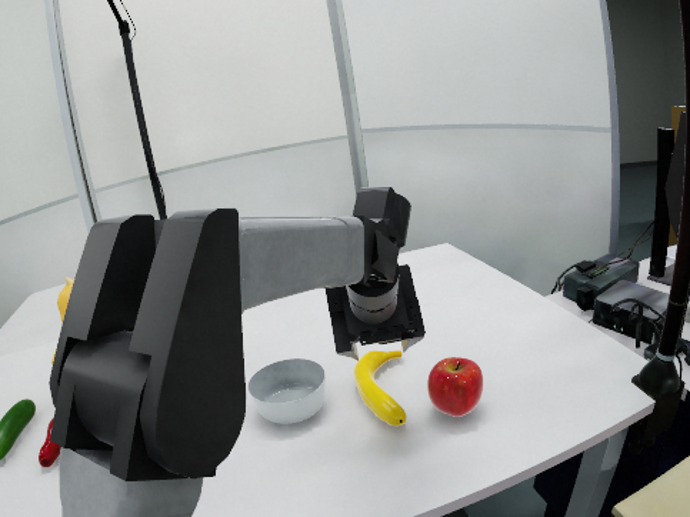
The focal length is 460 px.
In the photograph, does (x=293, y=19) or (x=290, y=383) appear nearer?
(x=290, y=383)

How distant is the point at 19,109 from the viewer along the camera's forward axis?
1.32 meters

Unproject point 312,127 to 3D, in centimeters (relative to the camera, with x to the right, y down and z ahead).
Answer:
(-12.3, -51.1, 175.3)

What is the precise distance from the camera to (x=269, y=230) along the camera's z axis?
274mm

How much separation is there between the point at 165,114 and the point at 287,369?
122.0 centimetres

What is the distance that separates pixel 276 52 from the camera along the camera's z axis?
5.321 ft

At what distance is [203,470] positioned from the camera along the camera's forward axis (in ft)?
0.62

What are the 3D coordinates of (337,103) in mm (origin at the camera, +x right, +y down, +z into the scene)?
(-24, -613, 1761)

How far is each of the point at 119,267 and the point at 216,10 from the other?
63.71 inches

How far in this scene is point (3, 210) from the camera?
54.67 inches

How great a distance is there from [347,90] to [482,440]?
59.57 inches

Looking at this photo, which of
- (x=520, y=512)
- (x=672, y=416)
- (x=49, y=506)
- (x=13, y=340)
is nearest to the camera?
(x=49, y=506)

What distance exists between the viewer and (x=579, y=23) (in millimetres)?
1192

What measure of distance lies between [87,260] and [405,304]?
0.42m

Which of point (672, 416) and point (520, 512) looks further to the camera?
point (520, 512)

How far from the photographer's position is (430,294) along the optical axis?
3.257ft

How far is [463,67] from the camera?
4.827 ft
